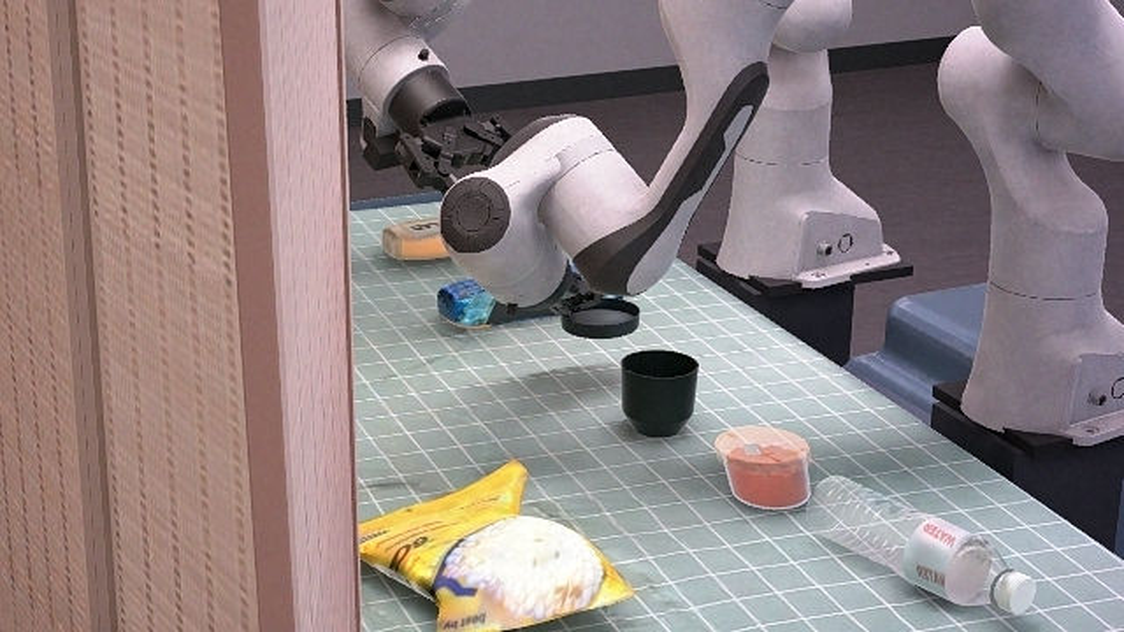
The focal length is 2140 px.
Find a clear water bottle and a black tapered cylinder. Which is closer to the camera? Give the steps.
Clear water bottle: at (833, 504), depth: about 186.4 cm
Black tapered cylinder: at (668, 397), depth: about 207.8 cm
Comparison: 186.4 < 207.8
Answer: clear water bottle
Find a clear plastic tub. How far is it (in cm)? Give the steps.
Position in the image: (796, 488)
Edge pixels: (730, 488), (809, 488)
Apparent size = 809 - 730 = 79 px
Real size: about 7.2 cm
Distance from the camera = focal length * real size / apparent size = 2140 * 7.2 / 79 = 195.0 cm
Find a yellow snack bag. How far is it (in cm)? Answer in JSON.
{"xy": [450, 546], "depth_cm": 177.5}
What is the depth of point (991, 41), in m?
1.974
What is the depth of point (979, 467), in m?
2.057
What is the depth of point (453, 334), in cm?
236.6
